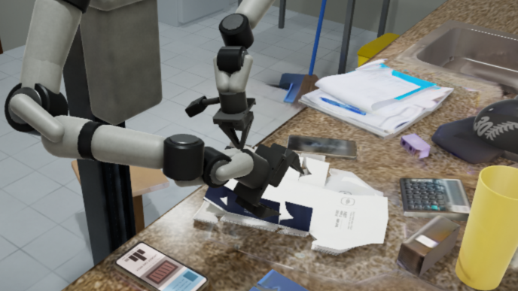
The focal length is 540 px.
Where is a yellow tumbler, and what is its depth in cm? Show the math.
Location: (498, 192)
Opposite edges: (478, 289), (509, 166)
Apparent size = sqrt((509 - 478)**2 + (289 - 166)**2) = 127 px
Physical size ~ 22.2 cm
Distance = focal length * physical size / apparent size = 540 * 22.2 / 127 = 94.4 cm
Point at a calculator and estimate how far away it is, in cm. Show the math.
Location: (424, 192)
Opposite edges: (401, 198), (469, 200)
Apparent size = sqrt((469 - 401)**2 + (200 - 198)**2) = 68 px
Physical size ~ 13.7 cm
Distance = focal length * physical size / apparent size = 540 * 13.7 / 68 = 108.8 cm
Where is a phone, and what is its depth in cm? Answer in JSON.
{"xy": [173, 274], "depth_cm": 96.5}
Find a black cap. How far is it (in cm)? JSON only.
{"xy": [501, 128], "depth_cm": 130.1}
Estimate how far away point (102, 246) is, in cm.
162.7
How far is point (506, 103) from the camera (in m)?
1.346
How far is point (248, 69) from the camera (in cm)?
111.8
